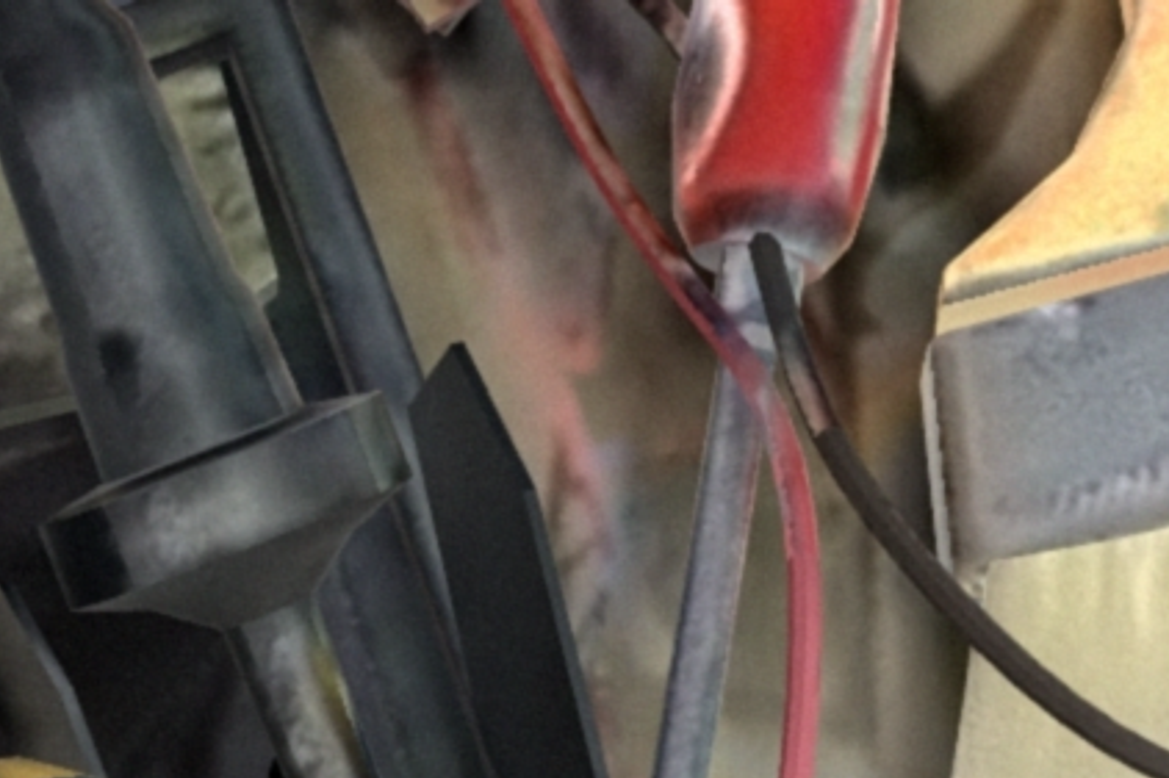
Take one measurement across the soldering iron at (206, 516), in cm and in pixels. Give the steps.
Actual size ≈ 3.9 cm
Edges: (44, 541), (398, 488)
Size in pixels = √((398 − 44)² + (541 − 488)²) = 358 px
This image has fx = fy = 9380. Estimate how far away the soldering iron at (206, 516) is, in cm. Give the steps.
Depth = focal length × actual size / size in pixels = 9380 × 3.9 / 358 = 102.2 cm
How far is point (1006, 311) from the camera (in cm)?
108.7
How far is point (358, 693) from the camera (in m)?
1.075
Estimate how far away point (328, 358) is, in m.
1.086
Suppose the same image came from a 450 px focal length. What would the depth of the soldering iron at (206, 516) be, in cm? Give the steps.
Depth = focal length × actual size / size in pixels = 450 × 3.9 / 358 = 4.9 cm
